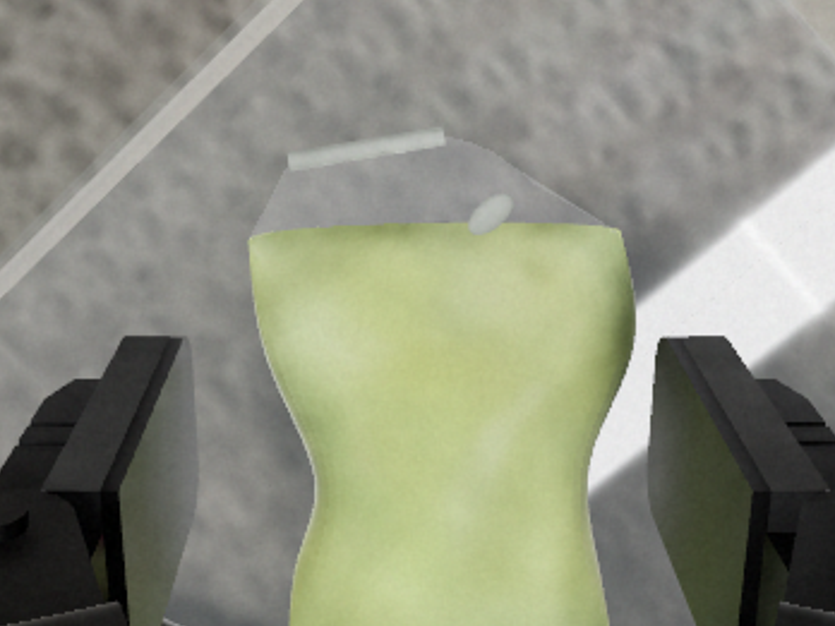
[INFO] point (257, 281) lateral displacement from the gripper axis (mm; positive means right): -19
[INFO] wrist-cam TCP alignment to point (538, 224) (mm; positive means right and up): (+13, +22)
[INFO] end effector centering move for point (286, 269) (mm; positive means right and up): (-15, +17)
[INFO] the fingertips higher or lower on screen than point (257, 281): lower
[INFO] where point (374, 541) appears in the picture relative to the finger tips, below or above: below
